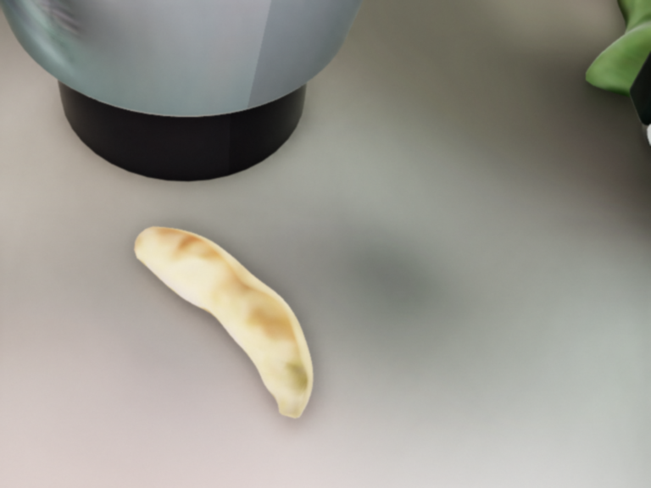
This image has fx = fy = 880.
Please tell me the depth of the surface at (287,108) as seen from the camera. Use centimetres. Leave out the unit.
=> 44.8
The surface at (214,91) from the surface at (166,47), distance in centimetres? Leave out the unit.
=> 3.6
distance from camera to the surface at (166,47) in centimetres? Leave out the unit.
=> 33.5
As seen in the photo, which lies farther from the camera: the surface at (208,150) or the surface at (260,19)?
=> surface at (208,150)
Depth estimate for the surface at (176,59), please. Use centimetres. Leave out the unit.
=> 34.3
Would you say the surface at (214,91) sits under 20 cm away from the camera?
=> no
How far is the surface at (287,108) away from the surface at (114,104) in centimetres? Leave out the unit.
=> 9.9
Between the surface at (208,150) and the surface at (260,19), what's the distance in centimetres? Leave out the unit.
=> 11.4
